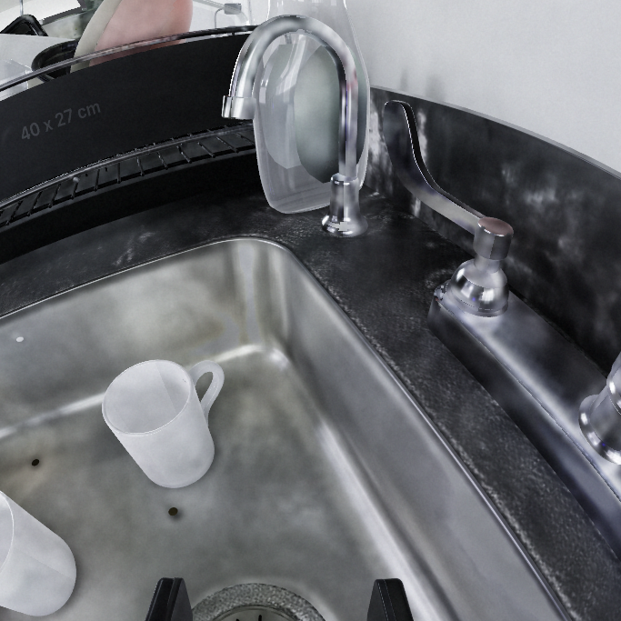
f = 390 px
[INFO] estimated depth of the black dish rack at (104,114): 262mm.
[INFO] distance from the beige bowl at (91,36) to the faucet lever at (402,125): 256mm.
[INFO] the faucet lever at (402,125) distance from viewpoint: 213mm.
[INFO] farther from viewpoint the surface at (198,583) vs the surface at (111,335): The surface at (111,335).
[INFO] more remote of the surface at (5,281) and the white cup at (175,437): The surface at (5,281).
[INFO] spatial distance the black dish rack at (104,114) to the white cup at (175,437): 263mm.
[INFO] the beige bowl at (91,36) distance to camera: 229mm.
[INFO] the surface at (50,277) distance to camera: 279mm.
